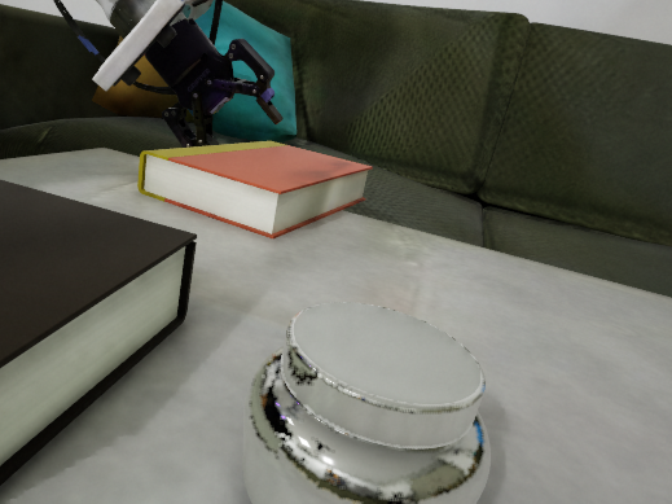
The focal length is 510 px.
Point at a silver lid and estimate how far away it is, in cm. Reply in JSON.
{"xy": [370, 373], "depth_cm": 14.5}
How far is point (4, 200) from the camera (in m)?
0.259
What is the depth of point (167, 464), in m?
0.181
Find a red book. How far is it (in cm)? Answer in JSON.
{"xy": [257, 185], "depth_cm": 42.9}
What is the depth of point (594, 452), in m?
0.231
